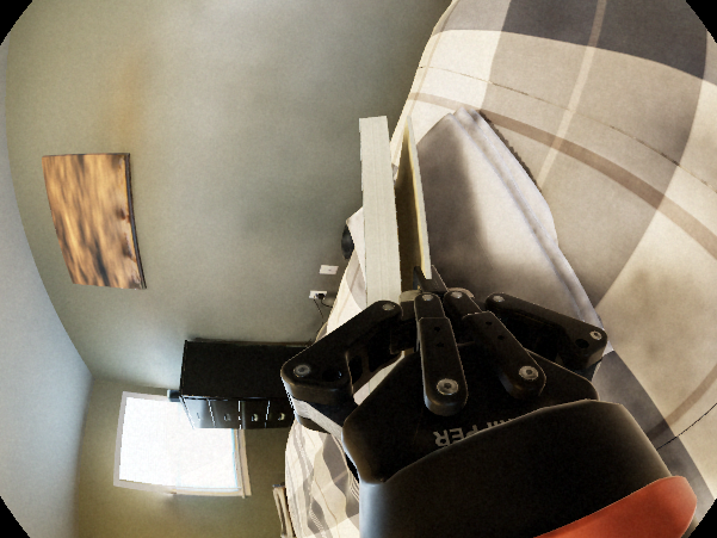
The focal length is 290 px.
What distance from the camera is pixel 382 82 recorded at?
4.060ft

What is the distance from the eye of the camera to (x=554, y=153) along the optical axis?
14.4 centimetres

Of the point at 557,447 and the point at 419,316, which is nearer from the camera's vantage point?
the point at 557,447

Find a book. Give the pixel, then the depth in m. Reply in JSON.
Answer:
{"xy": [390, 271], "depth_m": 0.150}

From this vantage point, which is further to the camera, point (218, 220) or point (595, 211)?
point (218, 220)

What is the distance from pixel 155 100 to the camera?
3.173ft

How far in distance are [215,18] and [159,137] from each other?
0.622 m

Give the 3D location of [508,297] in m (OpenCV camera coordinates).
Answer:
(0.067, 0.013, 0.118)

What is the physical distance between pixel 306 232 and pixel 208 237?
0.580 meters

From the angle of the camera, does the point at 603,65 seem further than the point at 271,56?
No

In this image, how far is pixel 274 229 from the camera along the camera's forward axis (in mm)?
1615

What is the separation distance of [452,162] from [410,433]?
189 mm

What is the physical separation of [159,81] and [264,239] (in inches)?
41.40

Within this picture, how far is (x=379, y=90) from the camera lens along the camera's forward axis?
126.0 centimetres

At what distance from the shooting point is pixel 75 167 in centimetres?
94.5

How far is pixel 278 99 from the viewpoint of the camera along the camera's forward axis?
1.168 m

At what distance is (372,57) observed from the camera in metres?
1.143

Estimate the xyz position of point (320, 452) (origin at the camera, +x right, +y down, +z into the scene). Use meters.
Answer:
(-0.072, 0.344, 0.469)
